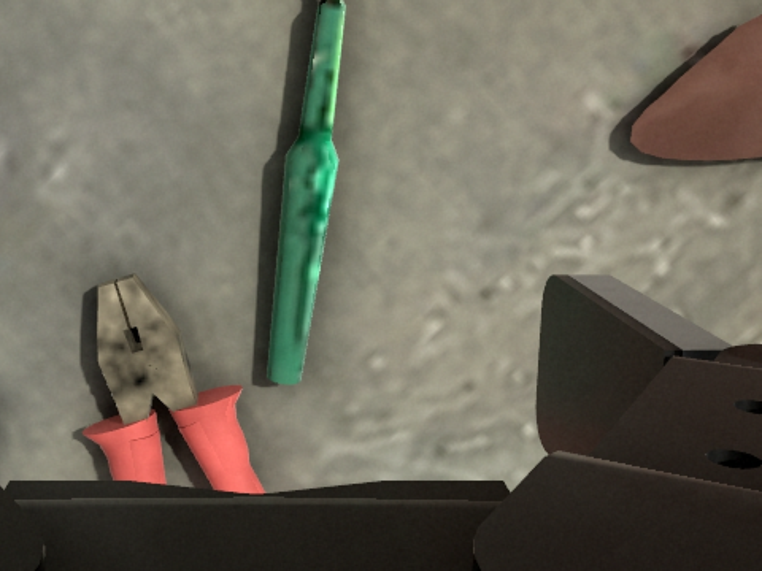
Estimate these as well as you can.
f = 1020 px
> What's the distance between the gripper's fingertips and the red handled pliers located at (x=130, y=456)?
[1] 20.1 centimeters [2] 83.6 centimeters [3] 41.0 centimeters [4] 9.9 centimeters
1
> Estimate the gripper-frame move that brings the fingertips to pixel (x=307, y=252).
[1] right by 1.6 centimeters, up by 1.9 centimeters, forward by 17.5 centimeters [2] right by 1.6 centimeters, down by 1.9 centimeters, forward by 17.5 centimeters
2
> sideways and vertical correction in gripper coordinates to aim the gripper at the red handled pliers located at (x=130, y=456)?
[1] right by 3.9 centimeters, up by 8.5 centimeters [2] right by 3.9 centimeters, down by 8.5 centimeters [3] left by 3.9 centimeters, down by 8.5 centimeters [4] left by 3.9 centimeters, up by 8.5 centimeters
3
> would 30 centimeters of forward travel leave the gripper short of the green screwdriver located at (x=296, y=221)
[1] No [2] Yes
1
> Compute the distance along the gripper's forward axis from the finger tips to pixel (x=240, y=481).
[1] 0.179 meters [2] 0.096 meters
1
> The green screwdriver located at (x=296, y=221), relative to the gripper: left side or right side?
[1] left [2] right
2
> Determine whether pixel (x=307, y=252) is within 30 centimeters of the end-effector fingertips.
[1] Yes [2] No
1
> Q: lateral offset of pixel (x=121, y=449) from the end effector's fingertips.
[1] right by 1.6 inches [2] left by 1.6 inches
2
